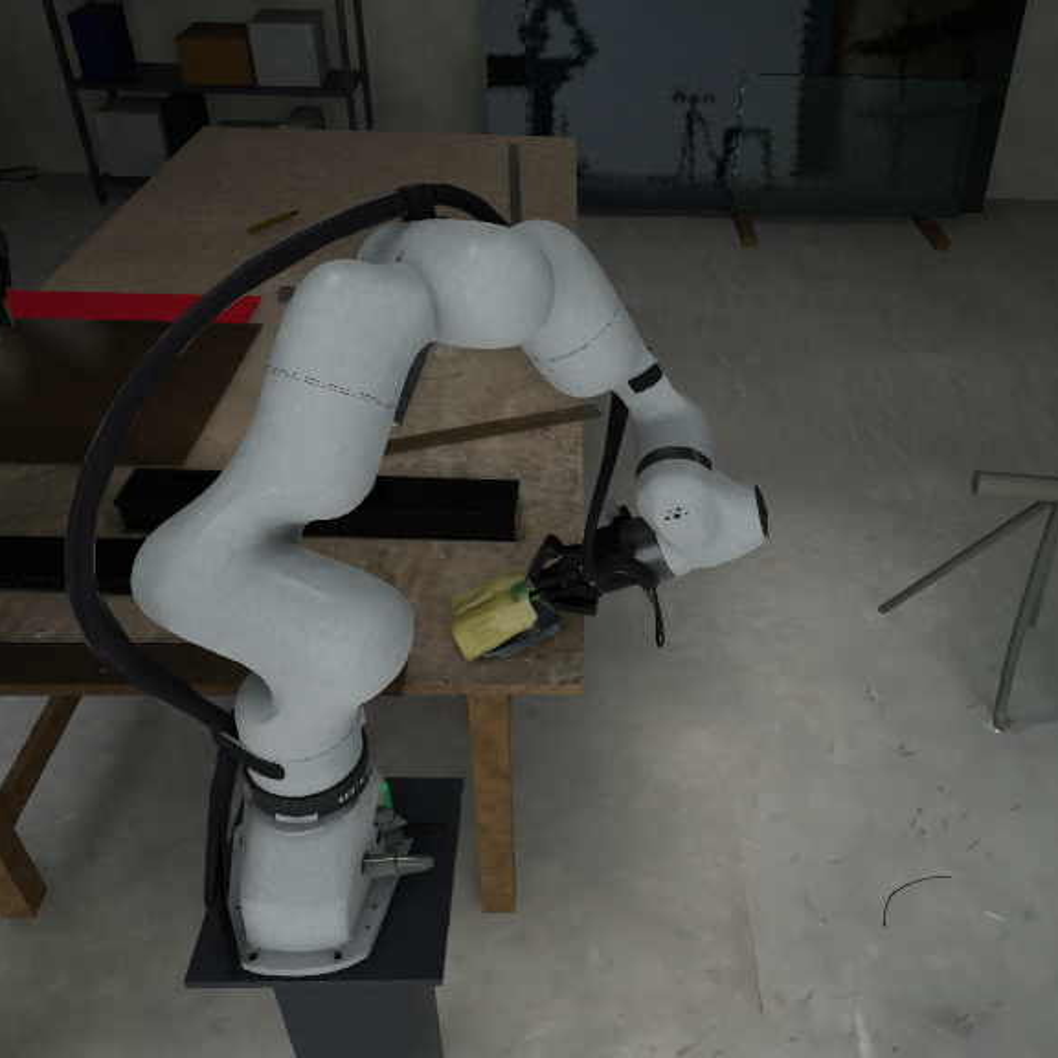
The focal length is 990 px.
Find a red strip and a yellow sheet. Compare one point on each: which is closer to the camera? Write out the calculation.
Red strip: at (123, 307), depth ≈ 204.6 cm
Yellow sheet: at (491, 619), depth ≈ 129.6 cm
Depths: 129.6 < 204.6
Closer: yellow sheet
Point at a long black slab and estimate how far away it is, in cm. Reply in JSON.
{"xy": [427, 502], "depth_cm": 146.0}
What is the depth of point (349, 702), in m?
0.809
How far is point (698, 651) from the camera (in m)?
2.436
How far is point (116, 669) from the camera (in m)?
0.820
